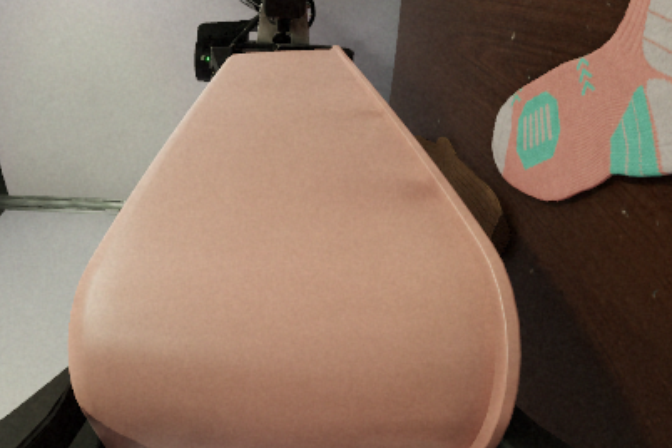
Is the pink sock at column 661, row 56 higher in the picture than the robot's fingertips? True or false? True.
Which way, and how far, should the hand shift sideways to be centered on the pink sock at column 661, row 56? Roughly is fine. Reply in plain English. The side offset from the fingertips to the pink sock at column 661, row 56 works out to 0.20 m to the right.
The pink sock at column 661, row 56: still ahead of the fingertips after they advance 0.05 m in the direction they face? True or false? True.
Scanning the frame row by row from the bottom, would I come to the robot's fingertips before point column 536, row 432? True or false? False.
